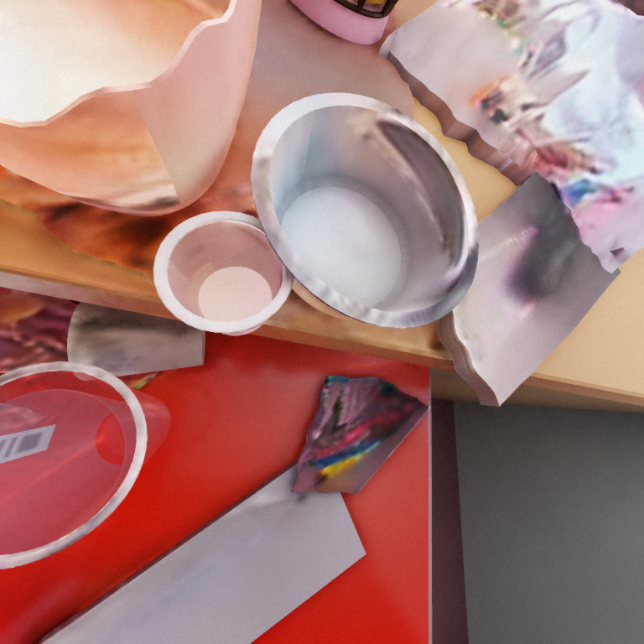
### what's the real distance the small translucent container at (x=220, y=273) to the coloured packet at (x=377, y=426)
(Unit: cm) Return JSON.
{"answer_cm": 23.3}

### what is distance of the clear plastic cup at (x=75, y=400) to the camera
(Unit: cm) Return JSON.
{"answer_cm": 17.2}

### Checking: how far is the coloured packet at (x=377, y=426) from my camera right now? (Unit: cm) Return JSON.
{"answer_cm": 27.7}

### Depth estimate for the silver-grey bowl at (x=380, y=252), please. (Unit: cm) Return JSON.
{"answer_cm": 18.0}

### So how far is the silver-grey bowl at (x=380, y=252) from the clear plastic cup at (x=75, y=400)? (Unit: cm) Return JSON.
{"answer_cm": 24.3}

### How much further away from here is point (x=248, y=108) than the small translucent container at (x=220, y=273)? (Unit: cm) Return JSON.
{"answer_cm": 3.2}

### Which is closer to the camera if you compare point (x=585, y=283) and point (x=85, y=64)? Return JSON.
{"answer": "point (x=85, y=64)"}

